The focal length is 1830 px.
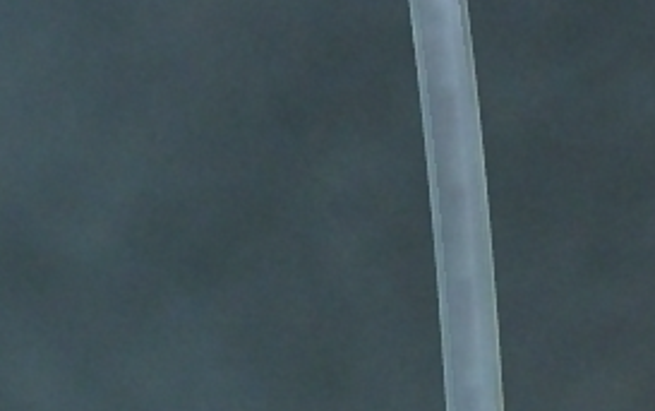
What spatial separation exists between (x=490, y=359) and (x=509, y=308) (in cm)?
12.0

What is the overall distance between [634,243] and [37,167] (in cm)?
8.5

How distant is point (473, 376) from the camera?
5.46 inches

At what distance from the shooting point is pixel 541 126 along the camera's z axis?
0.848 feet

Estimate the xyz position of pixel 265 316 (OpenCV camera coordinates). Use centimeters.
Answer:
(-0.9, 1.6, 26.1)

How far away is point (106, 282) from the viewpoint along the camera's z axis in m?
0.26

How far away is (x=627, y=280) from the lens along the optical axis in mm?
257

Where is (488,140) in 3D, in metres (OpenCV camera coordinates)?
(0.023, -0.009, 0.259)

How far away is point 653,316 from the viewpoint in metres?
0.26

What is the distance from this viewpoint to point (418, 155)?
260 mm

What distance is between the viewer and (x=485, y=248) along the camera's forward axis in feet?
0.46

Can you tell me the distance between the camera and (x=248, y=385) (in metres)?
0.26

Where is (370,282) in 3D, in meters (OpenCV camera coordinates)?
(0.006, 0.011, 0.260)

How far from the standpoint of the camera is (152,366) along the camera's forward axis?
262mm
